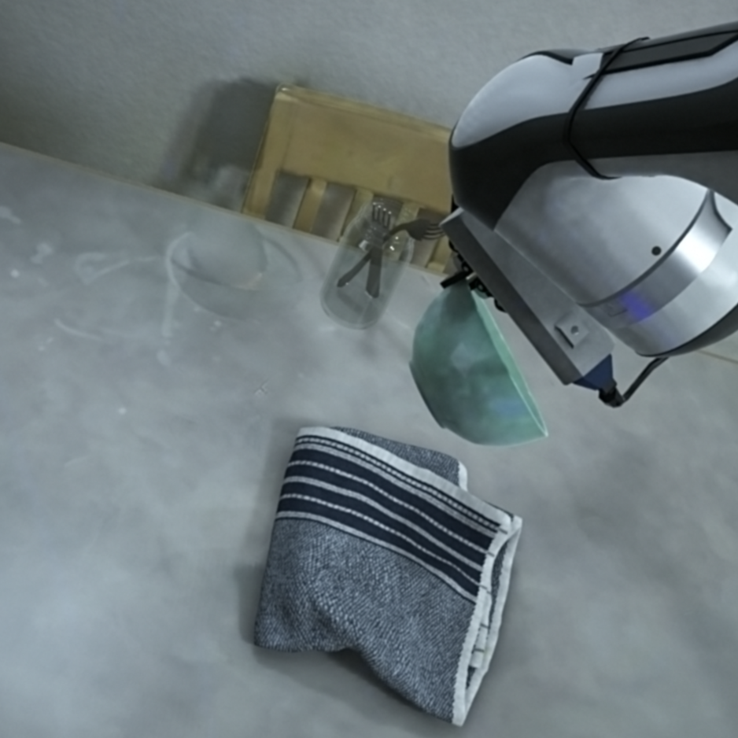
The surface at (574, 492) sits 108.4 cm from the camera.
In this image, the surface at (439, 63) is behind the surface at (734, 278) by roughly 74.2 cm.
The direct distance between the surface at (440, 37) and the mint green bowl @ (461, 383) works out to 62.0 cm.
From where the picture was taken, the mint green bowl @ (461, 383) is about 77.0 cm away.
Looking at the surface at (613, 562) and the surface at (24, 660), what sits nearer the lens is the surface at (24, 660).
